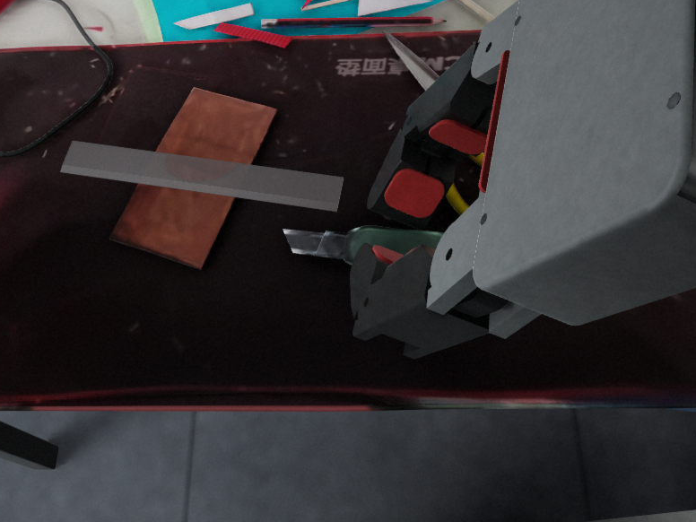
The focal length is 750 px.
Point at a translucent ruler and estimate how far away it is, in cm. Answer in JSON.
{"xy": [256, 186], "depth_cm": 54.2}
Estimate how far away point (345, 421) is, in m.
1.187
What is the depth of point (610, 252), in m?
0.238
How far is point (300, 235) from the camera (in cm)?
50.7
